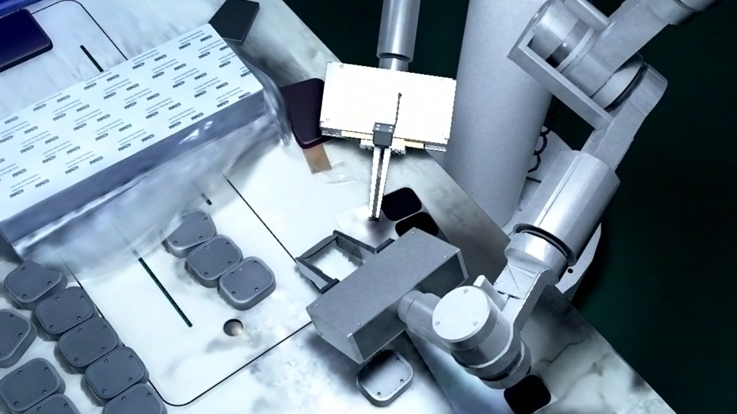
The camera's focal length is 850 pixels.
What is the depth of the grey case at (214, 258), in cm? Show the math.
Actual size: about 6.4 cm
Opposite edges: (195, 278), (232, 241)
Apparent size = sqrt((232 - 195)^2 + (278 - 241)^2) = 52 px
Distance = focal length * actual size / apparent size = 850 * 6.4 / 52 = 104.6 cm
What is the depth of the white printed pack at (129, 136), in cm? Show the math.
Actual size: about 22.2 cm
Opposite edges: (100, 72), (173, 230)
Apparent size = sqrt((173 - 100)^2 + (230 - 72)^2) = 174 px
Distance = focal length * actual size / apparent size = 850 * 22.2 / 174 = 108.4 cm
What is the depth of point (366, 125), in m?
1.07
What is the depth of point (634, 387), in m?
1.03
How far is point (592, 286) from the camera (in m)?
1.95
